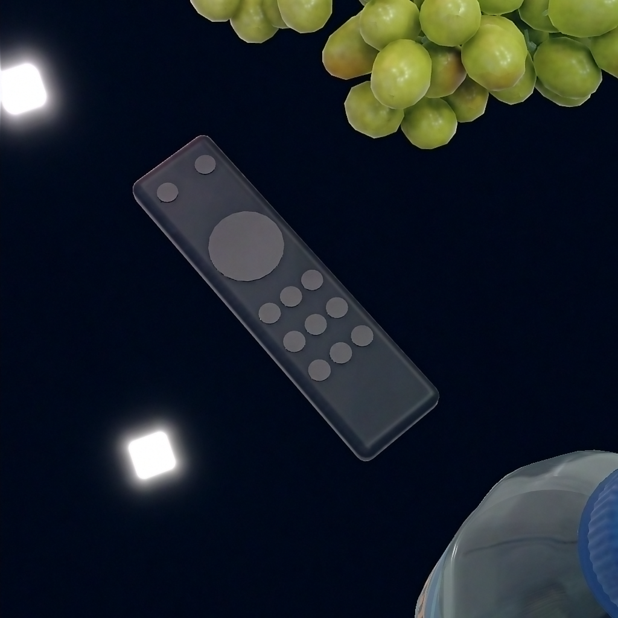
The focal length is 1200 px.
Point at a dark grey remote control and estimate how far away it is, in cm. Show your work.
Pixel: (341, 381)
Edge pixels: (168, 157), (404, 432)
Apparent size = √((404 − 168)² + (432 − 157)²) = 362 px
Real size ≈ 13.7 cm
Distance from the camera = focal length × real size ÷ apparent size = 1200 × 13.7 ÷ 362 = 45.4 cm
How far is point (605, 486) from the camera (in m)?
0.20
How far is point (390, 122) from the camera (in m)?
0.44
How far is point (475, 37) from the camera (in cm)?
40.7
